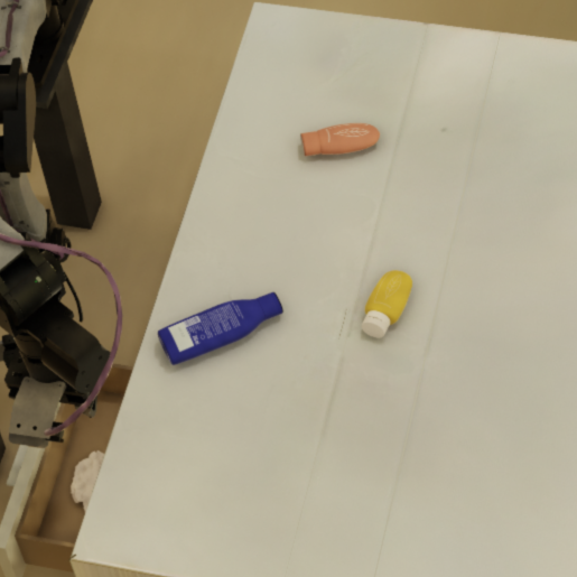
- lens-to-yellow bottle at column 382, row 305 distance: 8 feet.
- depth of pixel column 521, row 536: 8 feet.
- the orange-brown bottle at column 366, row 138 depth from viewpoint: 9 feet.
